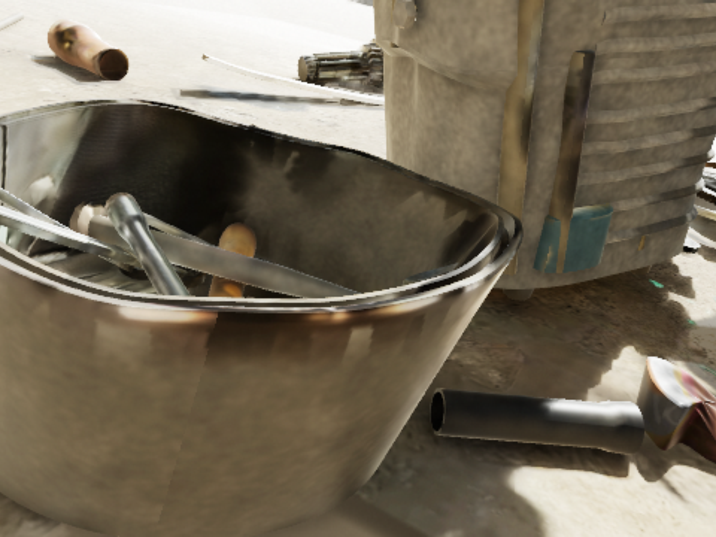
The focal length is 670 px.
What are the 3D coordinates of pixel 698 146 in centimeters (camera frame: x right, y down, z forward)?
(31.2, -11.2, 63.7)

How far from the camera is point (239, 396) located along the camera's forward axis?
0.280 m

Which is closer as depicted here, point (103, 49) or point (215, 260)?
point (215, 260)

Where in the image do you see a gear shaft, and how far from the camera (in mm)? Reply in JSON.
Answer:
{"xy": [348, 67], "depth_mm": 1445}

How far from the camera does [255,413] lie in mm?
286

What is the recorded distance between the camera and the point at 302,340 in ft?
0.907

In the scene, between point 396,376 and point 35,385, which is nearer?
point 35,385

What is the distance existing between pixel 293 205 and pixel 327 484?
277mm

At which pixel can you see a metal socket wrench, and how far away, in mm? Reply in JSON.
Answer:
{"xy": [142, 246], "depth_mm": 435}

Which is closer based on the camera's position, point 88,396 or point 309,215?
point 88,396

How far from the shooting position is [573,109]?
0.535 metres

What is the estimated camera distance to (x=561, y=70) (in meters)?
0.523

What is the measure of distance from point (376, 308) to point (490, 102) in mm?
309

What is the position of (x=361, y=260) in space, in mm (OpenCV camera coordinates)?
(3, -7, 537)

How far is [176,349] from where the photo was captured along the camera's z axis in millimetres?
263

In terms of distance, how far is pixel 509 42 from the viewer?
0.503 m

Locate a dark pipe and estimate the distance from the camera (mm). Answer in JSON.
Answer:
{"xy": [479, 416], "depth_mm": 438}

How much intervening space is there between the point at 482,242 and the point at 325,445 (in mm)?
150

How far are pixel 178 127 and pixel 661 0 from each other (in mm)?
392

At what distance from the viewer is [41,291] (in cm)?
25.5
